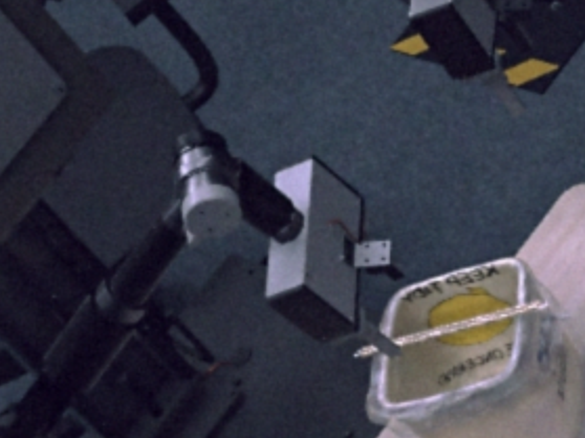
pixel (9, 84) camera distance: 8.6 ft
pixel (544, 5) distance from lens: 13.1 ft
which farther pixel (342, 422) vs pixel (246, 242): pixel (246, 242)
depth of pixel (103, 307): 7.8 ft
depth at pixel (3, 330): 9.9 ft
distance pixel (544, 5) to pixel (246, 242): 1.9 ft
distance pixel (103, 307) to pixel (342, 422): 2.5 ft
